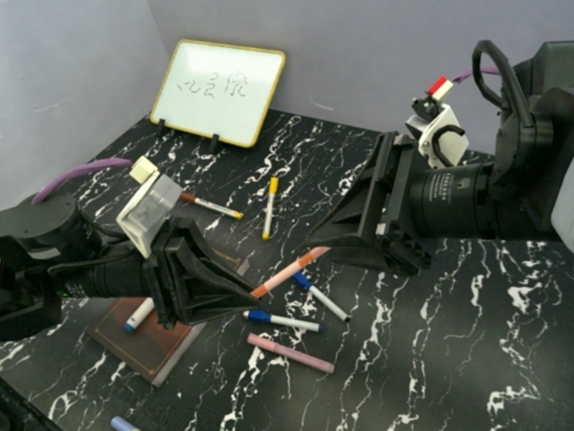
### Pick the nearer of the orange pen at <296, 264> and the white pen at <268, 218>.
The orange pen sits closer.

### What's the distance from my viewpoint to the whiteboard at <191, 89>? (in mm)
About 794 millimetres.

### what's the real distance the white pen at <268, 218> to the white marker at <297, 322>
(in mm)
196 millimetres

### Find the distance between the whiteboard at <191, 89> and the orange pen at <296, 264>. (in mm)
Looks like 600 millimetres.

